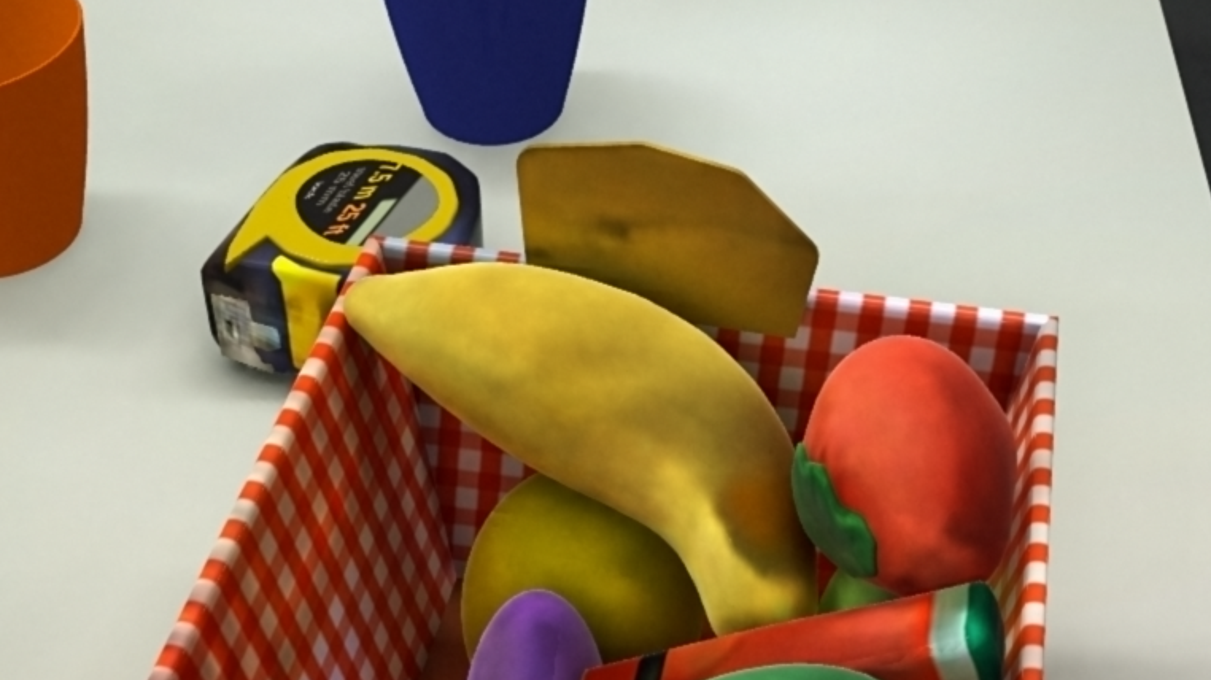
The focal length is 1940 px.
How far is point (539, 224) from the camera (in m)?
0.476
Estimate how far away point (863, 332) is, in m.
0.485
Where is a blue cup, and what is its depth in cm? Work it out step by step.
Location: (469, 42)
Opposite edges: (384, 4), (586, 4)
Span in the image = 586 - 384 = 202 px
Actual span ≈ 6.8 cm
Depth = focal length · actual span / span in the image = 1940 · 6.8 / 202 = 65.3 cm
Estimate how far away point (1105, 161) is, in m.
0.706
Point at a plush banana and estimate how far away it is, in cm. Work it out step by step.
Location: (728, 491)
Opposite edges: (448, 265), (816, 573)
Span in the image = √((816 - 448)² + (573 - 265)²) = 480 px
Actual span ≈ 11.2 cm
Depth = focal length · actual span / span in the image = 1940 · 11.2 / 480 = 45.3 cm
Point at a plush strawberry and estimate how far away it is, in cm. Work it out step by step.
Location: (890, 521)
Opposite edges: (867, 582), (958, 356)
Span in the image = √((958 - 867)² + (582 - 356)²) = 244 px
Actual span ≈ 5.2 cm
Depth = focal length · actual span / span in the image = 1940 · 5.2 / 244 = 41.3 cm
